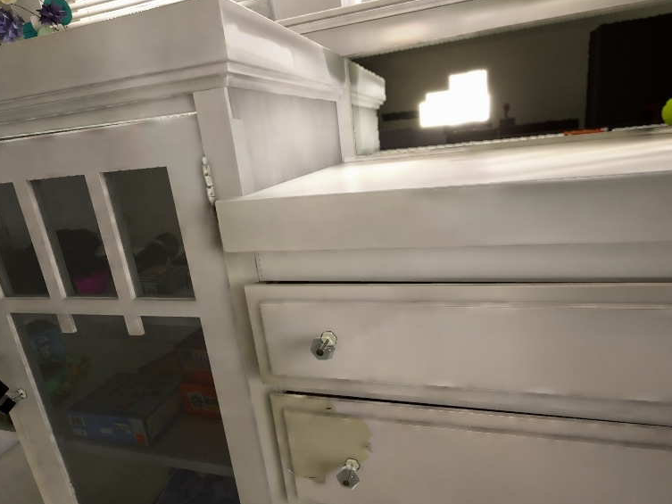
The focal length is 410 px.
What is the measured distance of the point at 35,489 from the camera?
1.092 meters

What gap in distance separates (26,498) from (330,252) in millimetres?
1164

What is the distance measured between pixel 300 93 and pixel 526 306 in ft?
1.544

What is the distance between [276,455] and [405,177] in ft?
1.471

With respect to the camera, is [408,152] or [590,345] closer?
[590,345]

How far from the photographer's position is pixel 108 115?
0.537 m

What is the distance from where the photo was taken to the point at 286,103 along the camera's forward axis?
0.631 meters

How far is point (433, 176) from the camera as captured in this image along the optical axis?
49.6cm

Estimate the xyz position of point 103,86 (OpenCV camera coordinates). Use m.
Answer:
(-0.278, -0.198, 0.497)

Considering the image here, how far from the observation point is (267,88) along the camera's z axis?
559 millimetres

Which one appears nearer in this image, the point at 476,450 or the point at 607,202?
the point at 607,202

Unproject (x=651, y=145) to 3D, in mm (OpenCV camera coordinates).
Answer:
(425, -143, 557)

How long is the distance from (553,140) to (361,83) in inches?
15.13

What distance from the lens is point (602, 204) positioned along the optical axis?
1.232 ft

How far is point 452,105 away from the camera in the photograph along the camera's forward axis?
0.805 m

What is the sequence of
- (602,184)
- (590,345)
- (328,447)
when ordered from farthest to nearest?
(328,447) → (590,345) → (602,184)

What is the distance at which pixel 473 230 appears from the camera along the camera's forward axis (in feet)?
1.361
